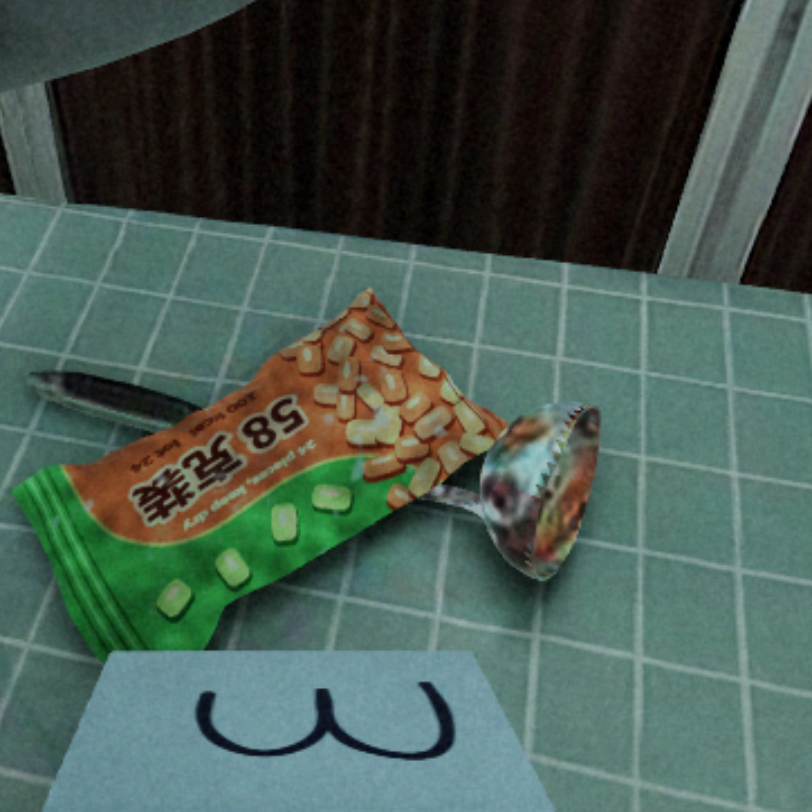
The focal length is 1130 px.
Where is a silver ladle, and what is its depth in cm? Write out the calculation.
Location: (517, 481)
Edges: (489, 533), (585, 404)
Span in pixels = √((585 − 489)² + (533 − 404)²) = 161 px
Actual span ≈ 6.2 cm
Depth = focal length × actual span ÷ span in pixels = 1130 × 6.2 ÷ 161 = 43.5 cm
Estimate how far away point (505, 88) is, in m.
0.739
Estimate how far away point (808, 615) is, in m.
0.445
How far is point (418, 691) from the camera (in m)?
0.191
